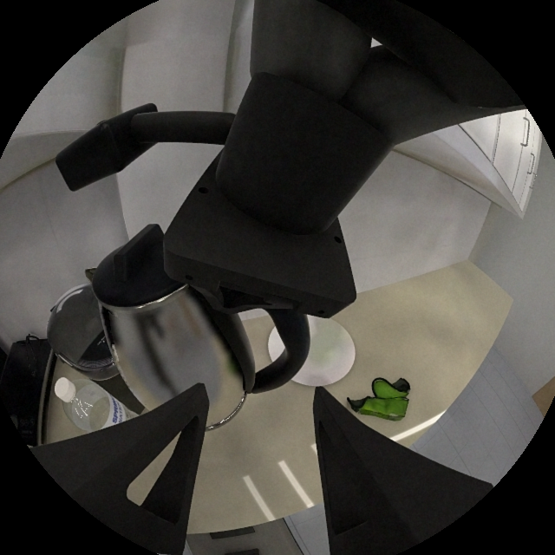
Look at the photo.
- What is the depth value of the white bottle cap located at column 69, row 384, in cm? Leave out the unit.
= 15.1
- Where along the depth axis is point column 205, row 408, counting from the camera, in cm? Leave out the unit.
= 7.4
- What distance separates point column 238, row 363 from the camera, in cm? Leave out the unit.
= 19.3
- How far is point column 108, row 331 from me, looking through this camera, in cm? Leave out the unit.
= 11.4
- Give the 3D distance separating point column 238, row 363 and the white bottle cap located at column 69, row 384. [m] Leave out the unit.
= 0.253
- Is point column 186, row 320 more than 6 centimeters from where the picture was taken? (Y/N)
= Y.
